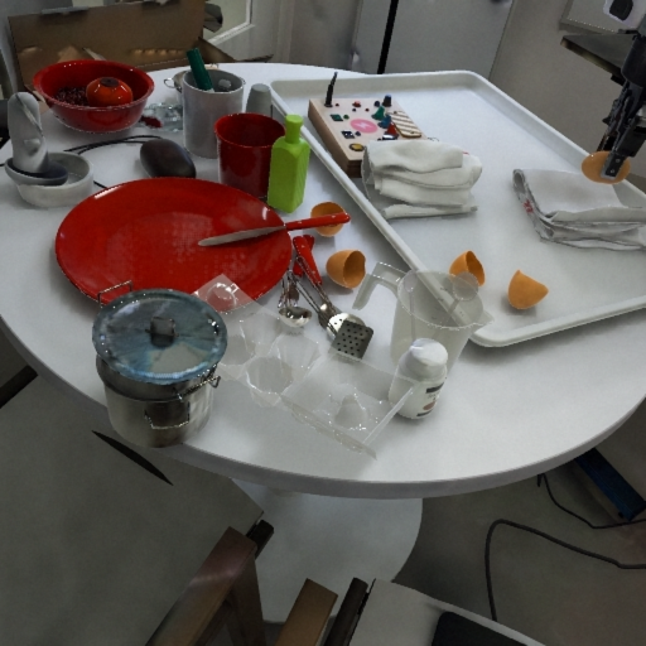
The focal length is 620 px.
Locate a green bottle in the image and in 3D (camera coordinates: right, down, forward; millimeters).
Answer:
[283, 157], at (-49, -203, 752)

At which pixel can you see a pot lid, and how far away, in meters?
[143, 347], 0.471 meters

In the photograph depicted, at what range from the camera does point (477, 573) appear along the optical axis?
1.258m

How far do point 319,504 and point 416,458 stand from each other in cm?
80.3

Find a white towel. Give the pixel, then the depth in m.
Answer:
(398, 187), 0.804 m

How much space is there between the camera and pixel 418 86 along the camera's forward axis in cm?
115.0

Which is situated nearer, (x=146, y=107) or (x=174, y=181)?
(x=174, y=181)

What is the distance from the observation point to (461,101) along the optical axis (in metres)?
1.145

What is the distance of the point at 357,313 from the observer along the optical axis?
67.9 cm

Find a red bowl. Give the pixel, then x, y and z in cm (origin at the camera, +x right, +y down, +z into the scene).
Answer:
(75, 70), at (-36.9, -37.7, 91.7)

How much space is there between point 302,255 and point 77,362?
10.82 inches

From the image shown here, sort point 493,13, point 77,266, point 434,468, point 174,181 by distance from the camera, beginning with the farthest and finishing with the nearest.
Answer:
point 493,13, point 174,181, point 77,266, point 434,468

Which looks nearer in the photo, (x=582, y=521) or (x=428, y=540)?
(x=428, y=540)

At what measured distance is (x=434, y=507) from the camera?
1.355m

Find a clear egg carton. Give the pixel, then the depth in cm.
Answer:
(266, 351), 57.3 cm

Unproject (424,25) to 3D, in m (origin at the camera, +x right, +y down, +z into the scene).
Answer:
(0.402, -1.176, 2.436)

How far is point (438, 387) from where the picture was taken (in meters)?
0.553

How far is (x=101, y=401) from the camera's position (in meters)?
0.545

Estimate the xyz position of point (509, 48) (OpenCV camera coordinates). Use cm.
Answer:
(73.0, -107.6, 241.4)

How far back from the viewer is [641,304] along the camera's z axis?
0.715 metres

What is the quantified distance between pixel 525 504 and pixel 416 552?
298 mm

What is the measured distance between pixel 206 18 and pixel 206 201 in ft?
2.933
